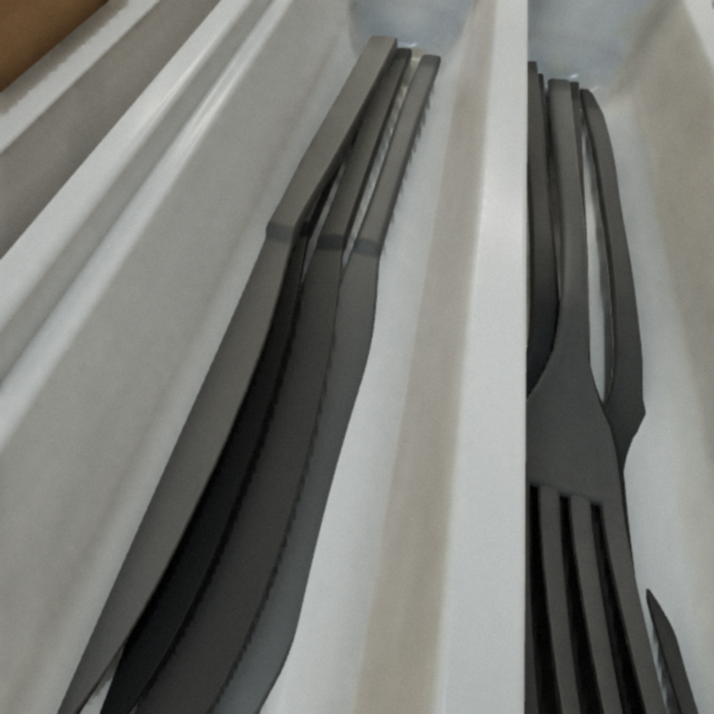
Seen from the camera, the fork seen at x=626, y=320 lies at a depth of 11 cm.
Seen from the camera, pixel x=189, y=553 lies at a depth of 8 cm.
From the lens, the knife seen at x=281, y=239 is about 11 cm away.
